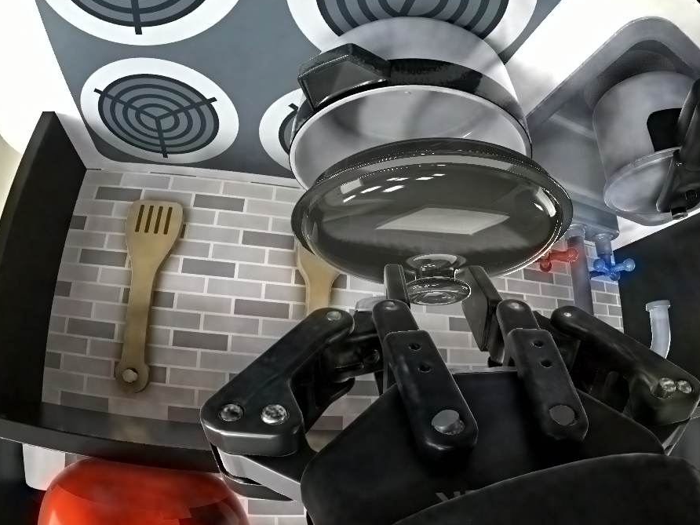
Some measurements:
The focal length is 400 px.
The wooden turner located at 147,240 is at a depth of 28.1 centimetres.
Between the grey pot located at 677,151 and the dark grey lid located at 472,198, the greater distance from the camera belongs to the grey pot.
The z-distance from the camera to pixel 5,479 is 15.9 centimetres.
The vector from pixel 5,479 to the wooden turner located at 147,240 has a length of 20.7 centimetres.
